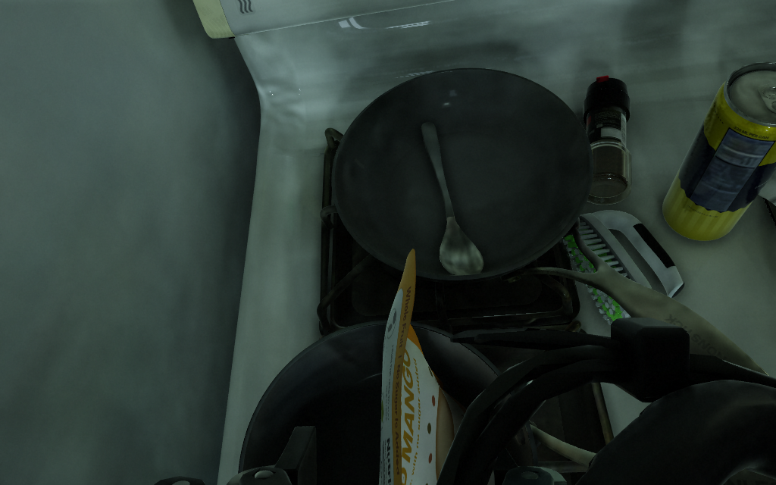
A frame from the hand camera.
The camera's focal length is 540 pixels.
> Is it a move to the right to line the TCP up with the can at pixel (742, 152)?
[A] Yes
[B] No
A
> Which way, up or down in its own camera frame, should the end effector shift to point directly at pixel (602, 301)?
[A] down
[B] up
B
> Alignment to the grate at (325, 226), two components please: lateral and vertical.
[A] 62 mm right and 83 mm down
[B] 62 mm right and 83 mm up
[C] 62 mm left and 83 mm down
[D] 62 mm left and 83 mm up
D
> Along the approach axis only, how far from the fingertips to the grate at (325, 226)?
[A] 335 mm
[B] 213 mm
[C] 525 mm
A
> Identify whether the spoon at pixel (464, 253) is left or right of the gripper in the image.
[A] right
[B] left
A
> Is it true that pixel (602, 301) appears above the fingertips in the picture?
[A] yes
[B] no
A
